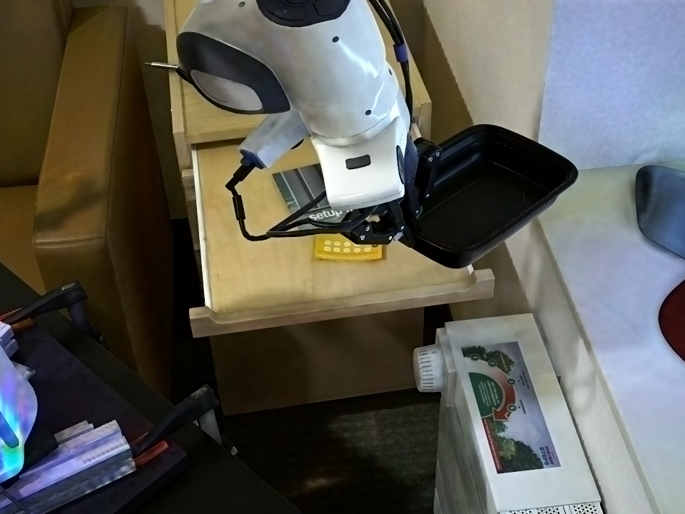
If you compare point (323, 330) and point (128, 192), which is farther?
point (323, 330)

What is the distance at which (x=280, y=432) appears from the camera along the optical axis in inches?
77.48

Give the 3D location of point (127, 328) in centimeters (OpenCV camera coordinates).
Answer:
(-32.6, 10.7, 149.3)

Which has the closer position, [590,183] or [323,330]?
[590,183]

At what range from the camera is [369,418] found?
1989mm

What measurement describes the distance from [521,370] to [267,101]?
620 millimetres

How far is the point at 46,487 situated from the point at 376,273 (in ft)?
1.697

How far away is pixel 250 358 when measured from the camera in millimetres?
1799

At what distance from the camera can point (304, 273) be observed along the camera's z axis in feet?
4.242

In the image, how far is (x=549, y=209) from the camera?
1248mm

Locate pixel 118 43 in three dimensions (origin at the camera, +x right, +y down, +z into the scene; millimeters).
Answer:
(-398, -379, 1754)

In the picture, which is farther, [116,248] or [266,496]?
[116,248]

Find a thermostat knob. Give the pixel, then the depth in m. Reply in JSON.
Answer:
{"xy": [427, 368], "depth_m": 1.308}

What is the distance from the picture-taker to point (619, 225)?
1221 millimetres

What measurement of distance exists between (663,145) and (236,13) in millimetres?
730

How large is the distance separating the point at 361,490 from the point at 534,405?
2.339 ft

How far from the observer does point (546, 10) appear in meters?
1.167

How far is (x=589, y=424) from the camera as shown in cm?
116.8
